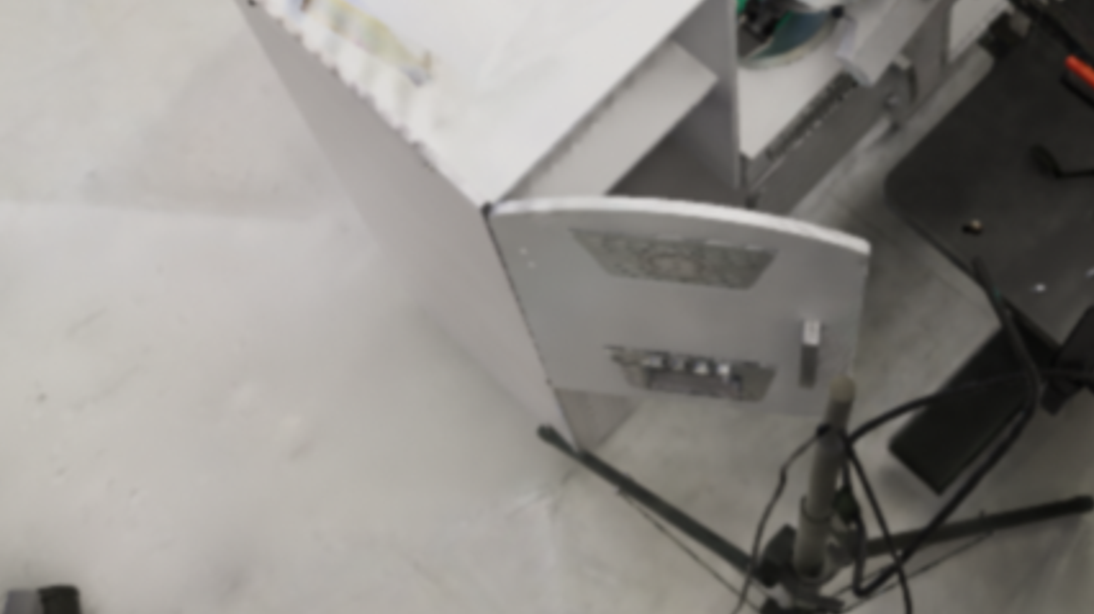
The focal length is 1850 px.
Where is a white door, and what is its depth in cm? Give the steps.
Location: (663, 268)
Edges: (511, 281), (860, 323)
Size in pixels = √((860 - 511)² + (323 - 281)²) = 352 px
Actual size ≈ 25.6 cm
Depth = focal length · actual size / size in pixels = 1850 · 25.6 / 352 = 134.5 cm
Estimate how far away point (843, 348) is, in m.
1.410
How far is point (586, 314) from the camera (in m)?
1.440
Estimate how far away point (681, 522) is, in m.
1.708
